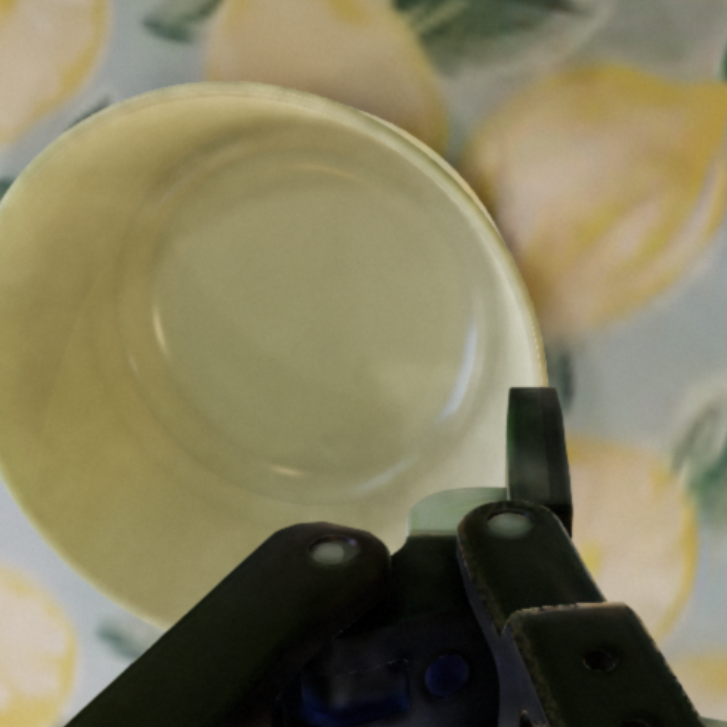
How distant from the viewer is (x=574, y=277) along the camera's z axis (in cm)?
32.7

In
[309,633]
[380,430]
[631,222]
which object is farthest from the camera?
[380,430]

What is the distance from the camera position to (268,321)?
1.142 ft

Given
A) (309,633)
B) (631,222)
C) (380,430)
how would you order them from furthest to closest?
(380,430) → (631,222) → (309,633)

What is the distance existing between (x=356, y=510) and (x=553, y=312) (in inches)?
3.19

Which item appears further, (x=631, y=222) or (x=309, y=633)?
(x=631, y=222)

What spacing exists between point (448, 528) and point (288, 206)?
20.9cm

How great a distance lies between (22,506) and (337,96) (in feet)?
0.445

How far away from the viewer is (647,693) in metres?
0.093

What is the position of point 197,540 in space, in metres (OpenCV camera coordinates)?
(-0.046, 0.049, 0.343)

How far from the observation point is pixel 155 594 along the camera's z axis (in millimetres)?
325

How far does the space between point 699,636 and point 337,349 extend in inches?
5.45

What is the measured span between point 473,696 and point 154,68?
249 mm

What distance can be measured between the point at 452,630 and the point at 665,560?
0.794 feet

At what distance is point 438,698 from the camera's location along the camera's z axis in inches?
4.95

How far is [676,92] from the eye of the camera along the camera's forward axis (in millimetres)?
303

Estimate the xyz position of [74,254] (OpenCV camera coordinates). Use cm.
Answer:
(-7.7, -3.0, 32.7)

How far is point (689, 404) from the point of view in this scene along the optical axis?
0.332 meters

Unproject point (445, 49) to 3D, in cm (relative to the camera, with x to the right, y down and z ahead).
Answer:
(2.2, -8.4, 31.3)

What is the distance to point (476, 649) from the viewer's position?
0.125 meters

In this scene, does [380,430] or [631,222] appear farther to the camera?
[380,430]

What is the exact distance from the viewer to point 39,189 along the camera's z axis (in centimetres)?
29.1
